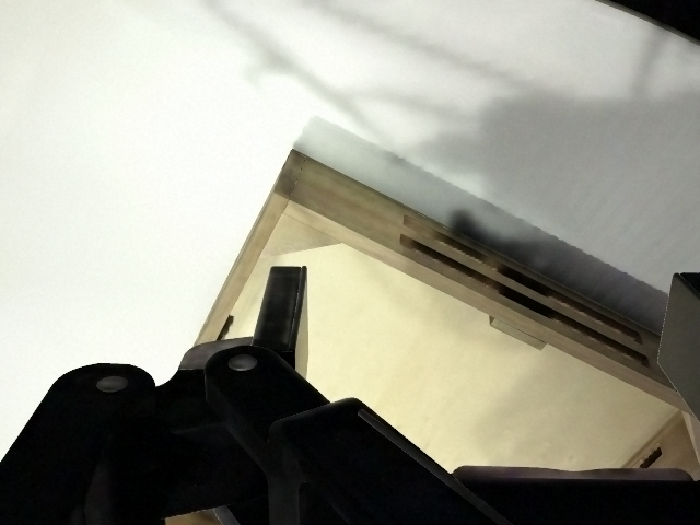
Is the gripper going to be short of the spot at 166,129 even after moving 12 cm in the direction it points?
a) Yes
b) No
a)
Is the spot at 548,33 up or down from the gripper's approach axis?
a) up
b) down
a)
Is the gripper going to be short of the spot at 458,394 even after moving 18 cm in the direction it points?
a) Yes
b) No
a)
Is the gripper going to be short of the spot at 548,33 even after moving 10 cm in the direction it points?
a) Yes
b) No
a)
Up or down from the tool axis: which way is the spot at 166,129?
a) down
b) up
a)
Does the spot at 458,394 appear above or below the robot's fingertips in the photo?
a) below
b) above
a)
